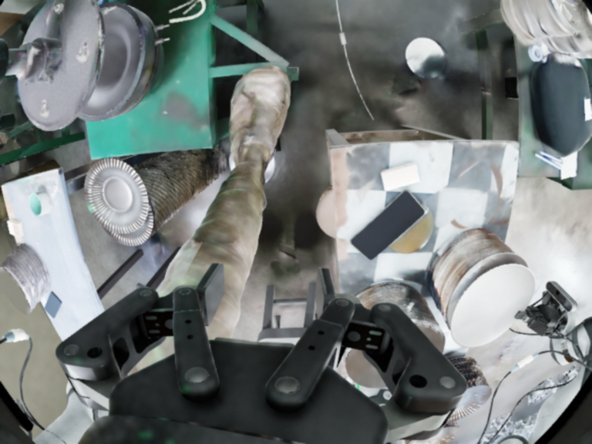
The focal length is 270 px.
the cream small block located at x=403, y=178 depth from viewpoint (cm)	50
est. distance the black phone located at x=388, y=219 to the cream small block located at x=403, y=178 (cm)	9
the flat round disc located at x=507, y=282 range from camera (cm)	43
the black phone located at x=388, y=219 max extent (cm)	17
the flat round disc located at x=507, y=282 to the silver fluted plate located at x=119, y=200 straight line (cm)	97
